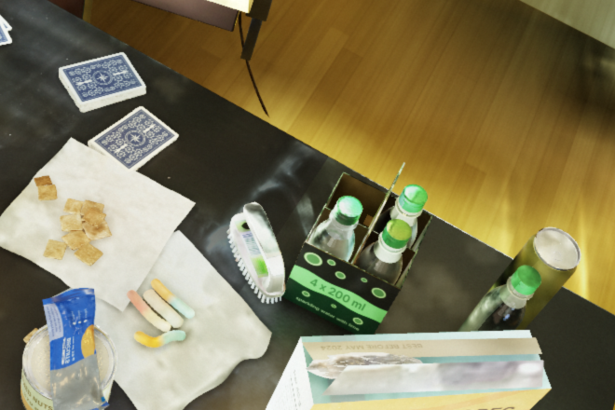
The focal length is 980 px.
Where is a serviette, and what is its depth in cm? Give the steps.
Location: (137, 225)
Edge pixels: (28, 184), (156, 258)
Size in the image = √((156 − 28)² + (258 − 184)²) = 148 px
Physical size ≈ 16.4 cm
Depth = focal length × physical size ÷ size in the image = 980 × 16.4 ÷ 148 = 108.6 cm
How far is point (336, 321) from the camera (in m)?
1.080
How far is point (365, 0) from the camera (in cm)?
261.6
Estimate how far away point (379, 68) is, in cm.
246.8
